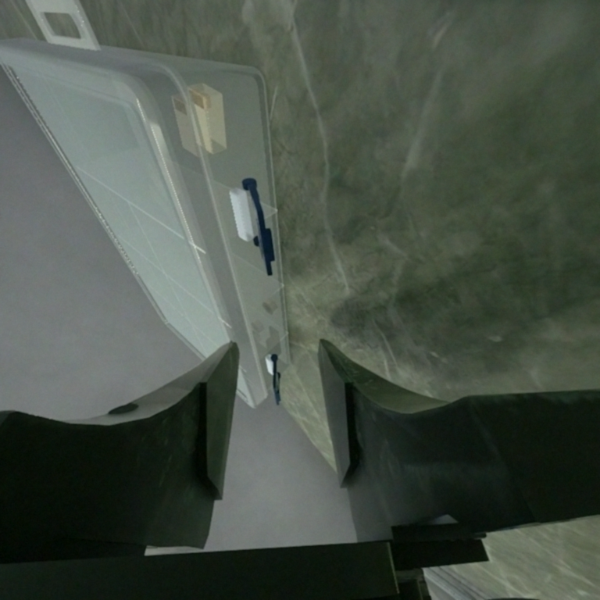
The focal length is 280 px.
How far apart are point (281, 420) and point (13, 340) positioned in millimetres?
295

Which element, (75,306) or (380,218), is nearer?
(380,218)

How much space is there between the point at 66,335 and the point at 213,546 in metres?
0.275

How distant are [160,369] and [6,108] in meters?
0.319

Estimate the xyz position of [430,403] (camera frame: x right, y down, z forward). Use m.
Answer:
(0.029, 0.023, 0.061)

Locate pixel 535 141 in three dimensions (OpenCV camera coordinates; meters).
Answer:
(0.050, -0.033, 0.058)

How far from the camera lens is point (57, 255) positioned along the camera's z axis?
0.936 ft

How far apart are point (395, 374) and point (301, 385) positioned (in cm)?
12.3

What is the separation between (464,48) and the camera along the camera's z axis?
0.057 m

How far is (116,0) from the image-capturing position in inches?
4.65

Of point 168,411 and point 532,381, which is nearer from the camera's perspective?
point 168,411

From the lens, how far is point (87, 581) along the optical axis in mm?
20

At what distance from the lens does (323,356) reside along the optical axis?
0.415 ft

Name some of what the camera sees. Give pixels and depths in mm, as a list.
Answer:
- clear plastic container (215, 212): 95 mm

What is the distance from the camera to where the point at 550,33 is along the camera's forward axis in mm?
49

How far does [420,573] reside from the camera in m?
0.082

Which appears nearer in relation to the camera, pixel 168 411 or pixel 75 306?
pixel 168 411

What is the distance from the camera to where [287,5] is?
7.5cm
